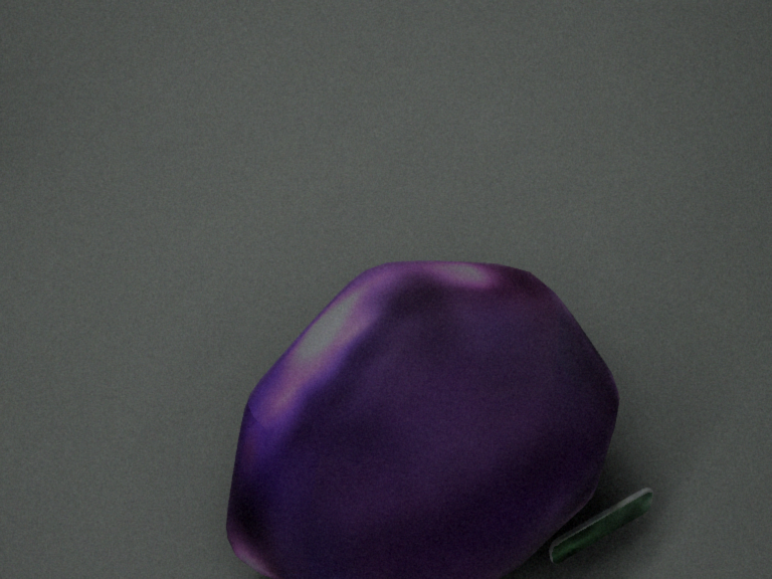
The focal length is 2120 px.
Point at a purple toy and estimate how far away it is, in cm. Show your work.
Position in the image: (519, 409)
Edges: (242, 419), (616, 419)
Span in the image = 616 - 242 = 374 px
Physical span ≈ 7.6 cm
Depth = focal length * physical span / span in the image = 2120 * 7.6 / 374 = 43.1 cm
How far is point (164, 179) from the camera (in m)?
0.535
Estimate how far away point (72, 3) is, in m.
0.586
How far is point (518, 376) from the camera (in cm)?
41.2
